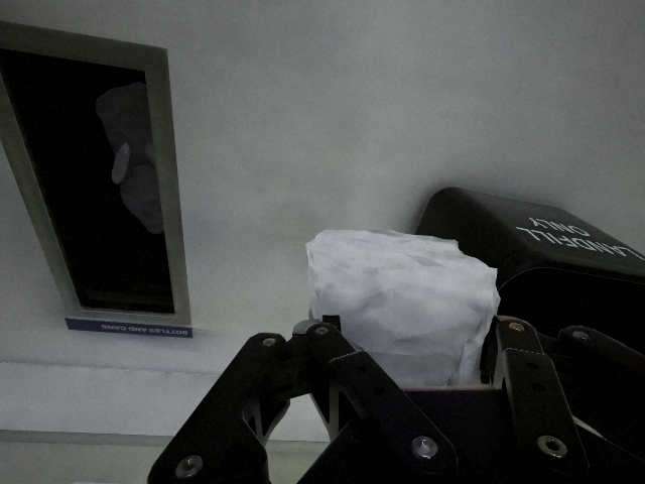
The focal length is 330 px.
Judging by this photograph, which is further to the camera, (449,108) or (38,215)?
(38,215)

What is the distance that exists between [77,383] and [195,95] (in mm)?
472

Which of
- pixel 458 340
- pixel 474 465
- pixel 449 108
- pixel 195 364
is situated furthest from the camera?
pixel 195 364

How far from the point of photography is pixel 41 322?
1.530 feet

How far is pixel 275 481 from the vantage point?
46.1cm

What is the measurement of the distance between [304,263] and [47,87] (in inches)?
18.66

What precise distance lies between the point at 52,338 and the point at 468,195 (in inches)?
23.27

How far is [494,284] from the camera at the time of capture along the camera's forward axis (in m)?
0.126

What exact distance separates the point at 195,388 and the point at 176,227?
28.3cm

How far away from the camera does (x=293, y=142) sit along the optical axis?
0.337 meters

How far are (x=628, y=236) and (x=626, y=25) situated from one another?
252mm

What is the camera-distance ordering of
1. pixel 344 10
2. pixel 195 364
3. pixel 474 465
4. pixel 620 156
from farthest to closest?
pixel 195 364 → pixel 620 156 → pixel 344 10 → pixel 474 465

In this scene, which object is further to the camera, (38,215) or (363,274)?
(38,215)

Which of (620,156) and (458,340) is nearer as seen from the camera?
(458,340)

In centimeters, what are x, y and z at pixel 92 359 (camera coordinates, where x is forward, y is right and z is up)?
(51.5, -35.7, -18.2)

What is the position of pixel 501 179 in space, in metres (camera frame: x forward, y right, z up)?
(0.368, 0.198, 0.069)

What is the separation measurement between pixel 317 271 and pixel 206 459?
83 millimetres

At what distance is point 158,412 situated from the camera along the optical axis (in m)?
0.483

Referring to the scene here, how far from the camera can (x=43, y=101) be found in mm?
494

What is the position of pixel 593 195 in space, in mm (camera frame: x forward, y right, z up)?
(383, 312, 54)

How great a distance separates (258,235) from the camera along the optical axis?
1.305 ft

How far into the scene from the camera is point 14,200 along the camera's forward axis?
1.187ft

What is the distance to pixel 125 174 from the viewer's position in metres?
0.563
